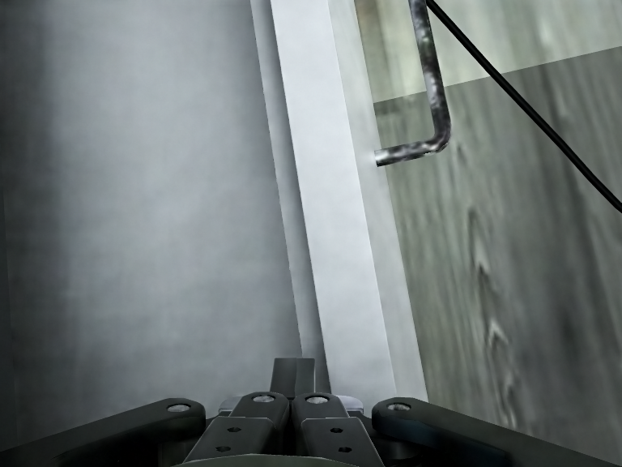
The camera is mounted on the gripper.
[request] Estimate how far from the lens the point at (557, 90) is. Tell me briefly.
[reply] About 101.6 centimetres from the camera.
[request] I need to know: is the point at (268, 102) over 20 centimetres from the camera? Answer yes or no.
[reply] yes
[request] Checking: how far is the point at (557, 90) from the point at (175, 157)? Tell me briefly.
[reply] They're about 80.9 centimetres apart.
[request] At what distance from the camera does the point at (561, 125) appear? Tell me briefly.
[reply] Around 100.5 centimetres.
